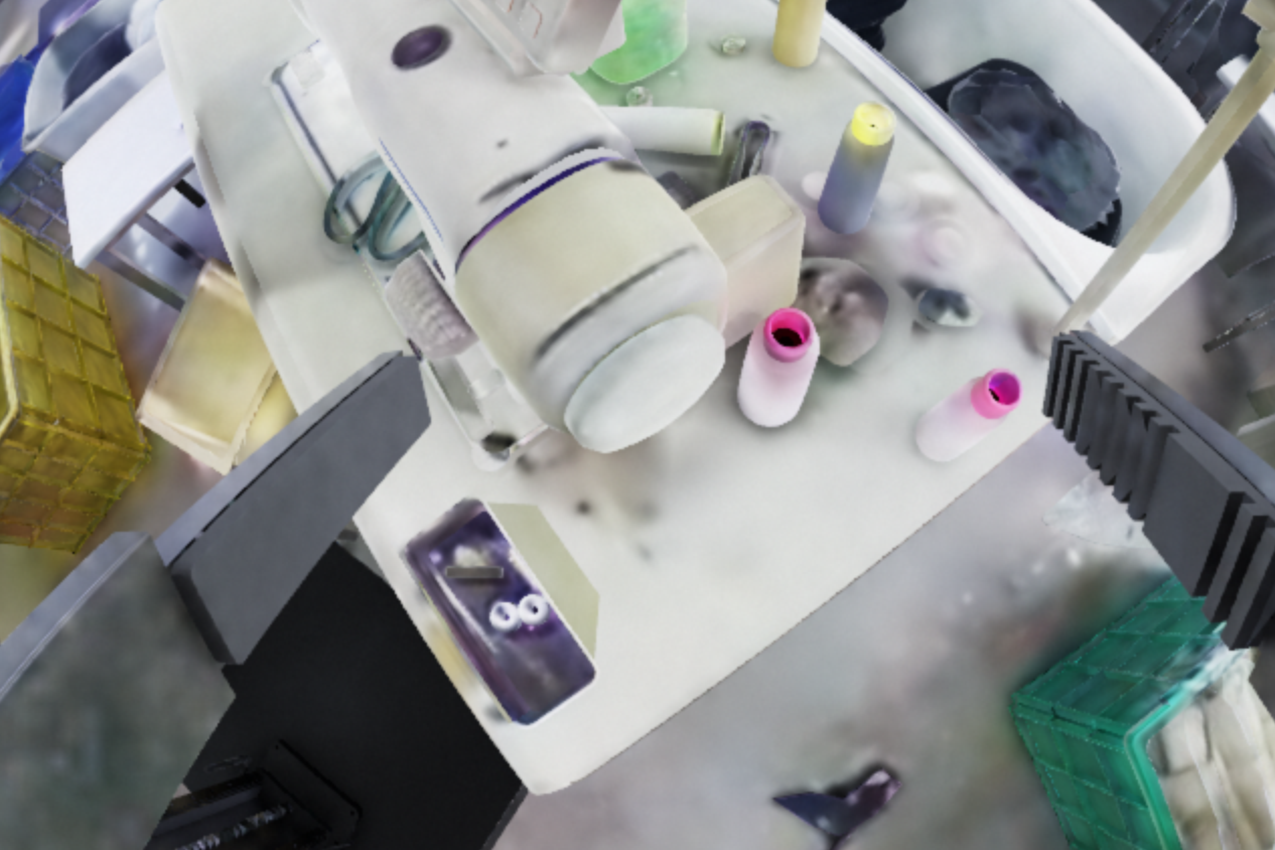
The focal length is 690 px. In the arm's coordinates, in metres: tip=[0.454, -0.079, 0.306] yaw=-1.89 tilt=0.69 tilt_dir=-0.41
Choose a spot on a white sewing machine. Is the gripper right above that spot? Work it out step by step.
White sewing machine: pixel (562, 194)
Going straight down, the gripper lands at: (711, 552)
Gap right in the picture ≈ -0.057 m
Gap up in the picture ≈ 0.121 m
Picture right, in the arm's axes = (cos(yaw), sin(yaw)) = (cos(-1.89), sin(-1.89)) = (-0.314, -0.949)
Picture up, in the arm's axes = (-sin(yaw), cos(yaw)) = (0.949, -0.314)
Move = gap right · picture right + gap up · picture up = -0.057 · (-0.314, -0.949) + 0.121 · (0.949, -0.314) = (0.133, 0.016) m
New position = tip + move = (0.454, -0.079) + (0.133, 0.016) = (0.587, -0.063) m
Length of the move = √(0.133² + 0.016²) = 0.134 m
Lined up (within 0.02 m)? 0.134 ≥ 0.02, so no
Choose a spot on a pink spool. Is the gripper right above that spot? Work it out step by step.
Pink spool: pixel (778, 393)
Going straight down, the gripper lands at: (711, 552)
Gap right in the picture ≈ 0.037 m
Gap up in the picture ≈ 0.082 m
Picture right, in the arm's axes = (cos(yaw), sin(yaw)) = (cos(-1.89), sin(-1.89)) = (-0.314, -0.949)
Picture up, in the arm's axes = (-sin(yaw), cos(yaw)) = (0.949, -0.314)
Move = gap right · picture right + gap up · picture up = 0.037 · (-0.314, -0.949) + 0.082 · (0.949, -0.314) = (0.066, -0.061) m
New position = tip + move = (0.454, -0.079) + (0.066, -0.061) = (0.520, -0.140) m
Length of the move = √(0.066² + (-0.061)²) = 0.090 m
Lined up (within 0.02 m)? 0.090 ≥ 0.02, so no
